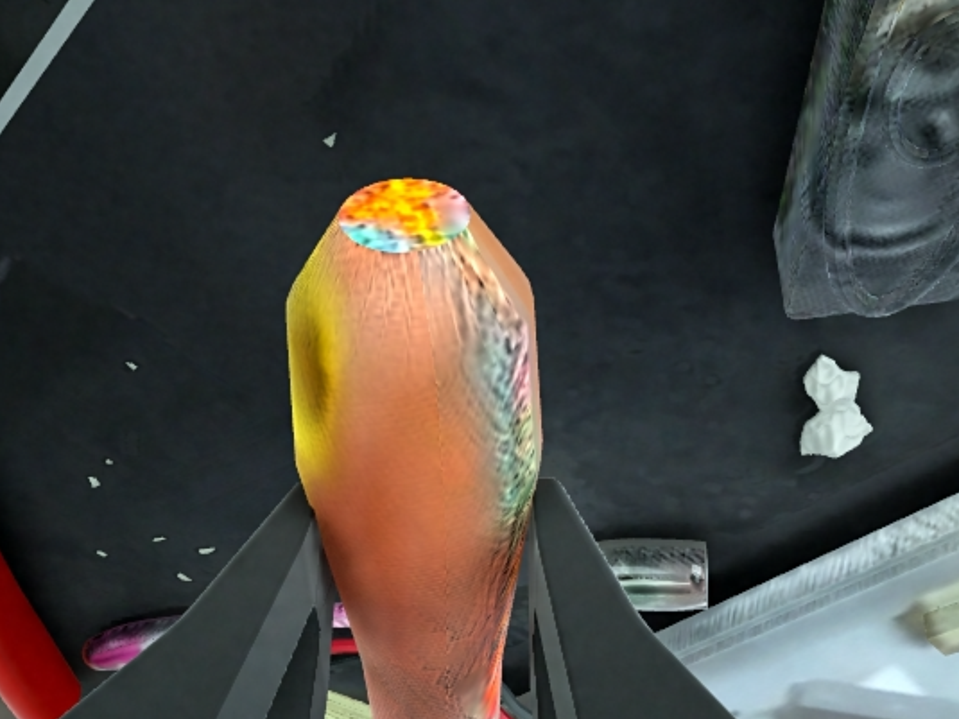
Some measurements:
* **nearer jaws the white paper scrap vs the red utility knife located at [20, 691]:** the white paper scrap
* **the dark grey oblong block z-depth:** 0.133 meters
* **lateral correction for the dark grey oblong block:** right
